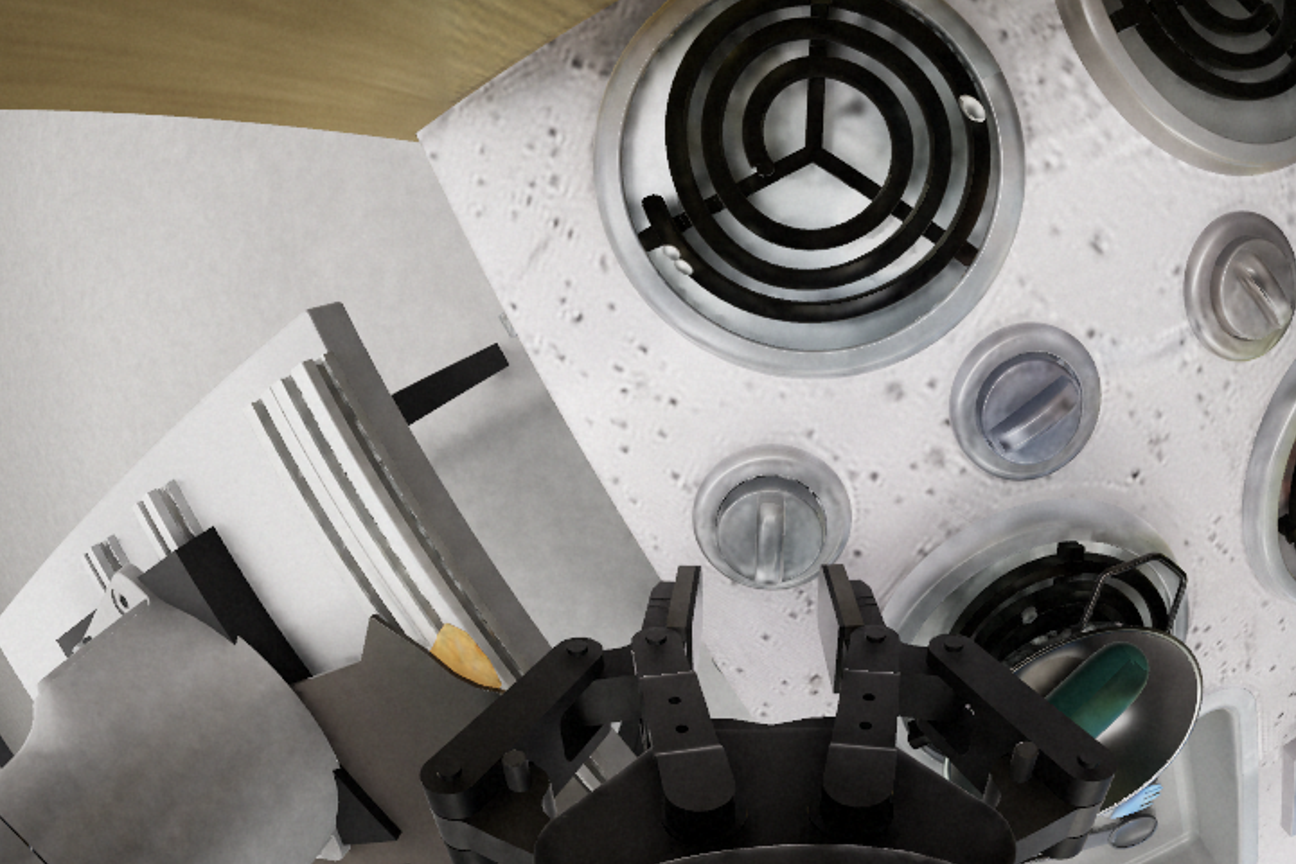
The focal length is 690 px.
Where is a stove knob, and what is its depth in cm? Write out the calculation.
Pixel: (784, 520)
Opposite edges: (715, 530), (825, 530)
Size in pixels = 825 - 715 = 110 px
Real size ≈ 3.6 cm
Depth = focal length × real size / size in pixels = 690 × 3.6 / 110 = 22.6 cm
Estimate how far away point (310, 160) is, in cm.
81.8
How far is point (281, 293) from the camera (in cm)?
86.8
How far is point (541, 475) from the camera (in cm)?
90.0
